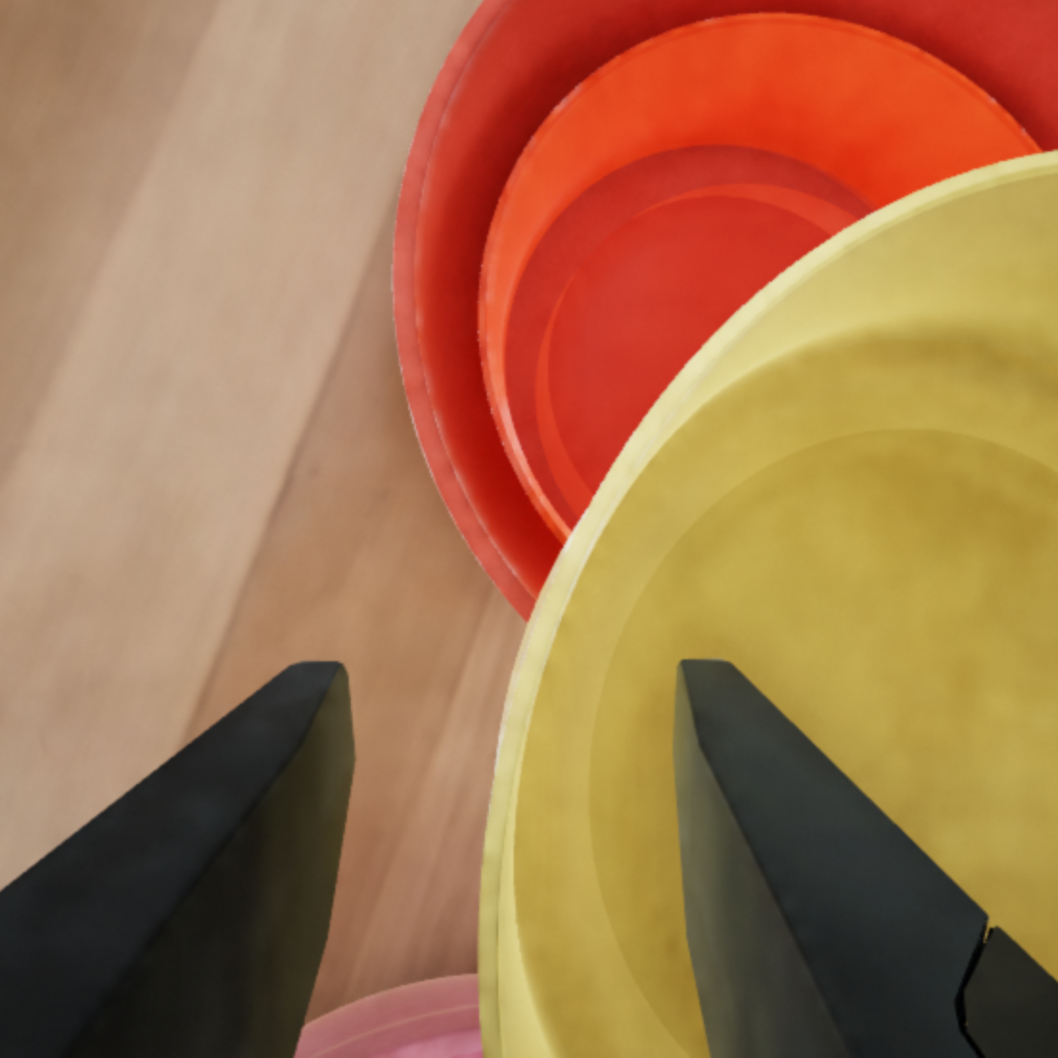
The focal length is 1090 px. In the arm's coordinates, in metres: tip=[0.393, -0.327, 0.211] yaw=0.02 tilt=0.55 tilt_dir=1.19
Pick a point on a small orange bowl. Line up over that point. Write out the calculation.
Small orange bowl: at (817, 106)
Spot straight below the gripper: (377, 611)
Error right in the picture: about 0.083 m
Error up in the picture: about 0.101 m
Picture right, in the arm's axes = (cos(yaw), sin(yaw)) = (cos(0.02), sin(0.02)) = (1.000, 0.020)
Picture up, in the arm's axes = (-sin(yaw), cos(yaw)) = (-0.020, 1.000)
Move = error right * picture right + error up * picture up = 0.083 * (1.000, 0.020) + 0.101 * (-0.020, 1.000) = (0.081, 0.103) m
Target = tip + move = (0.393, -0.327) + (0.081, 0.103) = (0.474, -0.224) m
Length of the move = sqrt(0.081^2 + 0.103^2) = 0.131 m
Already lined up (within 0.02 m)? 0.131 >= 0.02, so no
